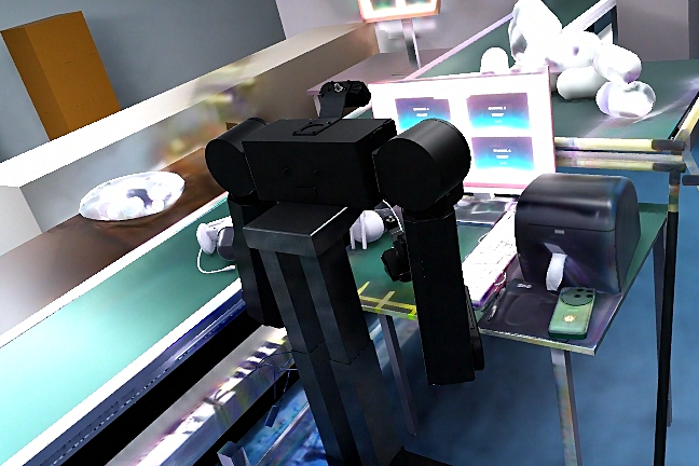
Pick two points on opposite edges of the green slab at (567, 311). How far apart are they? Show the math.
Actual size ≈ 7.8 cm
Opposite edges: (554, 308), (591, 317)
Size in pixels = √((591 − 554)² + (317 − 308)²) = 38 px
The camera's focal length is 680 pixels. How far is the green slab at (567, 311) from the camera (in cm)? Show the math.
Depth = focal length × actual size ÷ size in pixels = 680 × 7.8 ÷ 38 = 139.6 cm
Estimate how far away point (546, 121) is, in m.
1.668
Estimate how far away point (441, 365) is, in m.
1.178
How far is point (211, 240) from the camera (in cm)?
180.2
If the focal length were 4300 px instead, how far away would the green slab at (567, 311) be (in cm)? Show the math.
Depth = focal length × actual size ÷ size in pixels = 4300 × 7.8 ÷ 38 = 882.6 cm
